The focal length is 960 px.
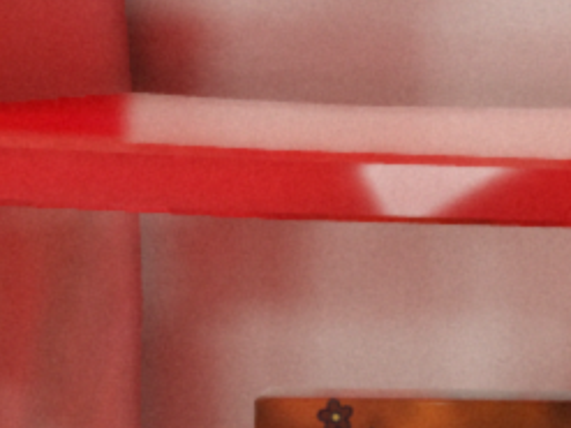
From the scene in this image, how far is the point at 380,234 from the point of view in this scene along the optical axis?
0.18 m

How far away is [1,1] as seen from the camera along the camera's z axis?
0.445 feet

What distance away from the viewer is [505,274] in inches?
6.81

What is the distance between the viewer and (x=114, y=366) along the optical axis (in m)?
0.18

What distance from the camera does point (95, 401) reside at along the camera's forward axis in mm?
169

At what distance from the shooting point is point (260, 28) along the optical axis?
0.17m

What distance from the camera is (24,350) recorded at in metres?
0.14

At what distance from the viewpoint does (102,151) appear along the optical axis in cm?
8.4
